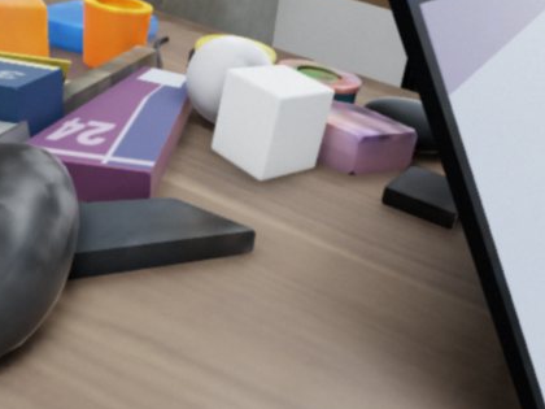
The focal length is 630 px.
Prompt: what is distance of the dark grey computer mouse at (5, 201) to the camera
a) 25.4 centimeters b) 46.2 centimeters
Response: a)

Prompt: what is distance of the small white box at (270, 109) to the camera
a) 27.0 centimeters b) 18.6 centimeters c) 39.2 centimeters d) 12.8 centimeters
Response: c)

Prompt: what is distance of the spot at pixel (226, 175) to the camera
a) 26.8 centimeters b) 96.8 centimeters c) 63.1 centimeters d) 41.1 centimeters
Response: d)

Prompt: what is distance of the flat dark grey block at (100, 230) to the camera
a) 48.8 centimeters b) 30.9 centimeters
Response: b)

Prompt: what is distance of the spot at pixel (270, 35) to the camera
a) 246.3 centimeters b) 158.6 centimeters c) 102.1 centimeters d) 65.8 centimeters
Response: a)

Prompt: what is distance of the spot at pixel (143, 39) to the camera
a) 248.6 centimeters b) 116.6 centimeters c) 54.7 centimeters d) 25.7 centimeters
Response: c)

